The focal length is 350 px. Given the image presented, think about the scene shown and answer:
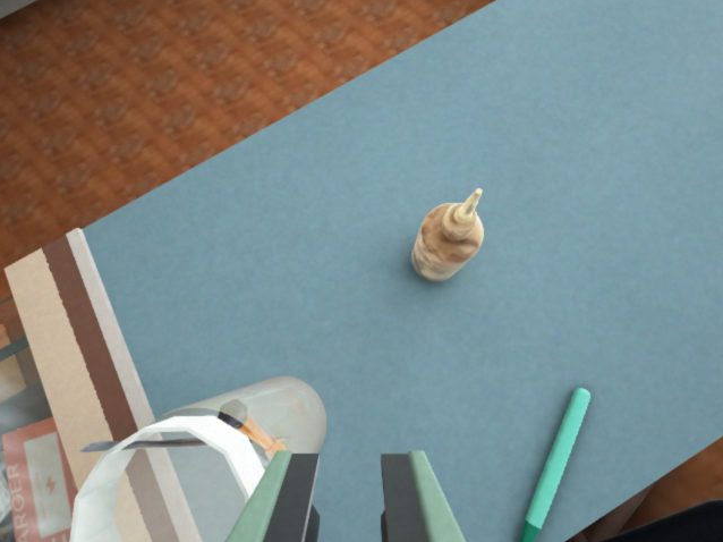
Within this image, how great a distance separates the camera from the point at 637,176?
0.291 m

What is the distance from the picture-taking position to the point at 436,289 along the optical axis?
0.921ft

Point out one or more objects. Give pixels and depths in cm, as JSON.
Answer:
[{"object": "green toothbrush", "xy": [576, 413], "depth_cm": 25.1}, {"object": "metal spudger", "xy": [175, 442], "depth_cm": 14.7}, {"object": "dropper bottle", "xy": [426, 259], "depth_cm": 23.0}]

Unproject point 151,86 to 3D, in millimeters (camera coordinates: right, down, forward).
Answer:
(-932, -817, 1567)

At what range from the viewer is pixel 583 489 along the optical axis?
24.8cm

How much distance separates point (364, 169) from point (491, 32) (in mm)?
178

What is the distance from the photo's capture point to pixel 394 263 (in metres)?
0.287

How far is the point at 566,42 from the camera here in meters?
0.319

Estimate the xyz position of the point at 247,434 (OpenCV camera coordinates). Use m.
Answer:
(-0.058, 0.083, 0.180)

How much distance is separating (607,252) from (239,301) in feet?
0.974

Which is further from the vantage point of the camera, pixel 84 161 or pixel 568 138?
pixel 84 161

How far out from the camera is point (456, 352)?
27.1 centimetres

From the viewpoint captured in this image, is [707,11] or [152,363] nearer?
[152,363]

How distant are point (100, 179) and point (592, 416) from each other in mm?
1834

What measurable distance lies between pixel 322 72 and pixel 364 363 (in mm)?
1583

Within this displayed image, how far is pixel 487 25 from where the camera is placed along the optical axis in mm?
327

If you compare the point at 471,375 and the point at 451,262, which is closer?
the point at 451,262

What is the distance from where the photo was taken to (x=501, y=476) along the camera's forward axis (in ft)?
0.826
